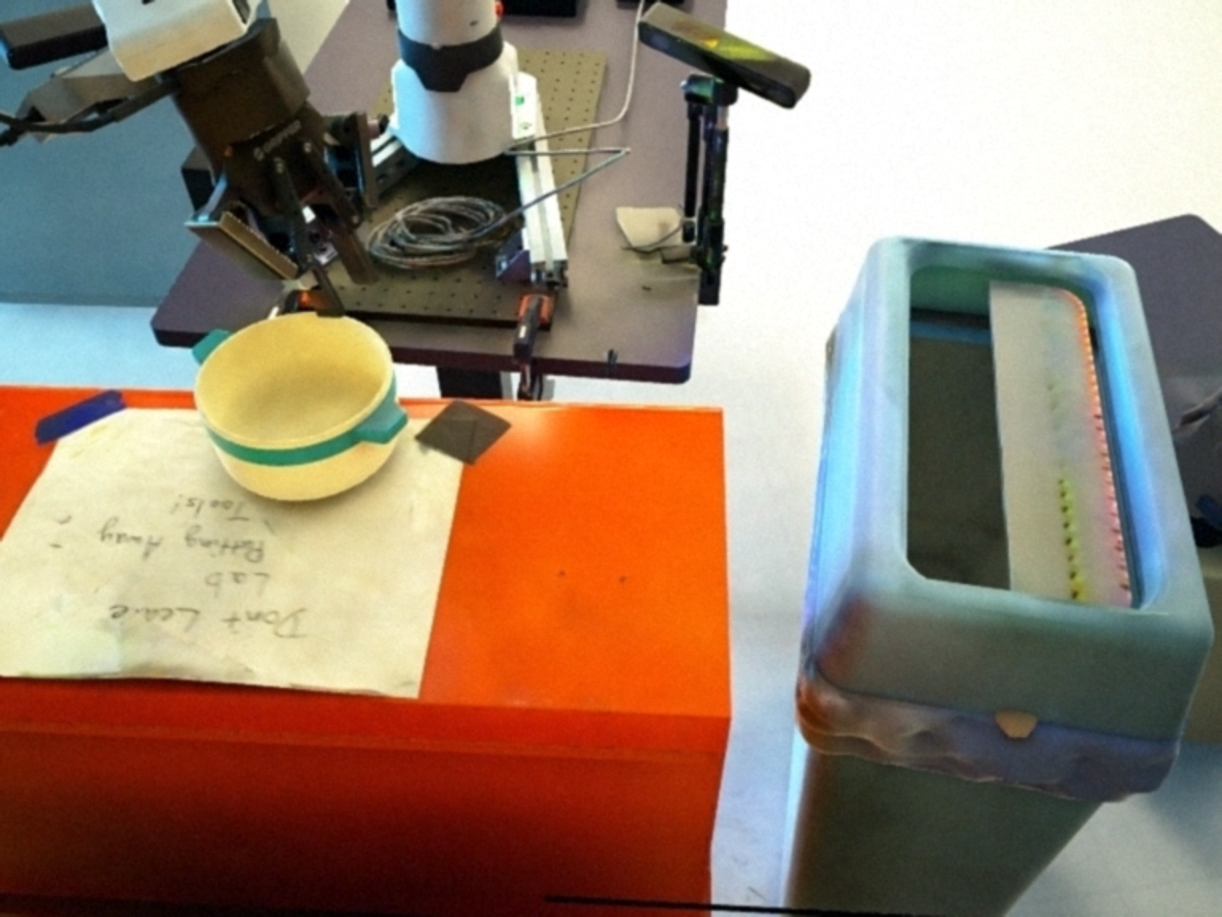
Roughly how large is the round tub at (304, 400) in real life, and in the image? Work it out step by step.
Actual span ≈ 11.8 cm
Edges: (205, 428), (396, 385)
Apparent span = sqrt((396 - 205)^2 + (428 - 385)^2) = 196 px
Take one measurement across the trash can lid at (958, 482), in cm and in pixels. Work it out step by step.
Actual span ≈ 29.1 cm
Edges: (827, 472), (1185, 500)
Apparent span = sqrt((1185 - 827)^2 + (500 - 472)^2) = 359 px
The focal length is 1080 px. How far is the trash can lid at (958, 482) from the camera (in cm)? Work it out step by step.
Distance = focal length * actual span / apparent span = 1080 * 29.1 / 359 = 87.5 cm
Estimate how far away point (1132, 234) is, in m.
1.717
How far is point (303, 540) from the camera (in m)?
0.678
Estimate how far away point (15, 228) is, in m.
2.211
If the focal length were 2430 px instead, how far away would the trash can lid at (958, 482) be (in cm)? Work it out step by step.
Distance = focal length * actual span / apparent span = 2430 * 29.1 / 359 = 197.0 cm
